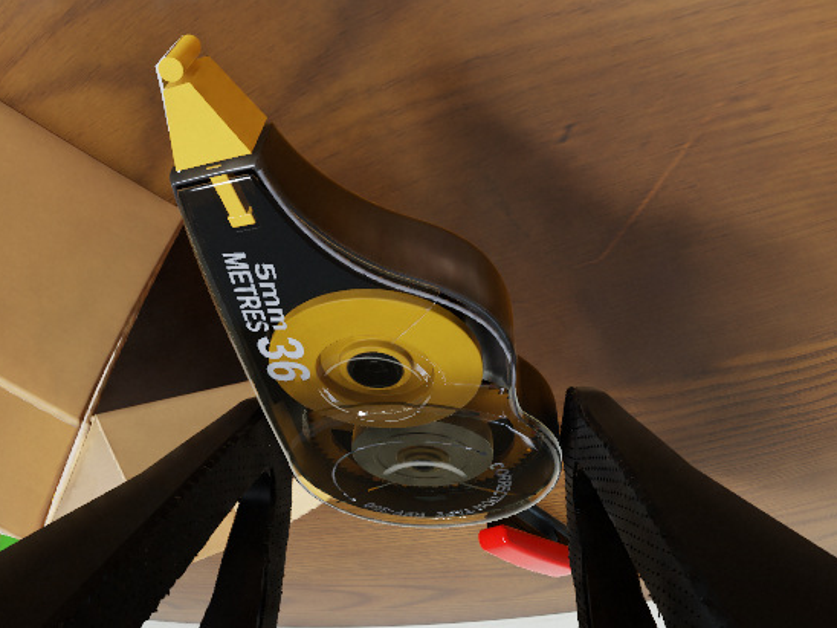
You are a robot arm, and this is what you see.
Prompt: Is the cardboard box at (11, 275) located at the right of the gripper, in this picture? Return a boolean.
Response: false

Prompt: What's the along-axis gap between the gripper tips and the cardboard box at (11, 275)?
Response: ~61 mm

